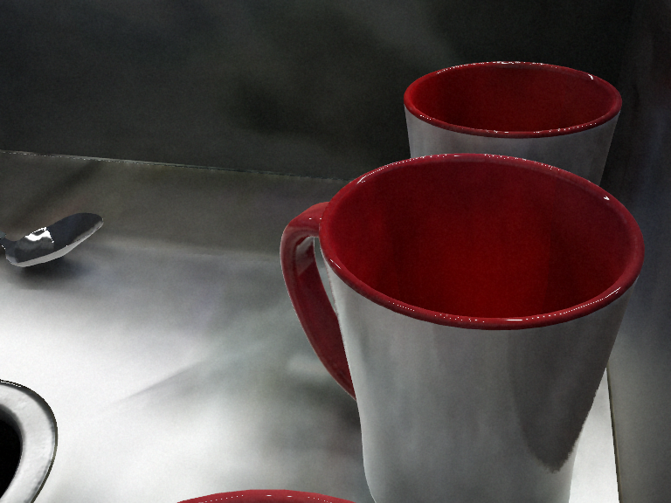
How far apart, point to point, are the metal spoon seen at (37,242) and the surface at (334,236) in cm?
29.3 cm
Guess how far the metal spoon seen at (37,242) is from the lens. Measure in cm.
40.2 cm
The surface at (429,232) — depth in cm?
22.2 cm
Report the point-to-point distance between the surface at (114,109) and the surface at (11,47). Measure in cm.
8.8 cm
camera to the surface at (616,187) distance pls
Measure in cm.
31.4 cm
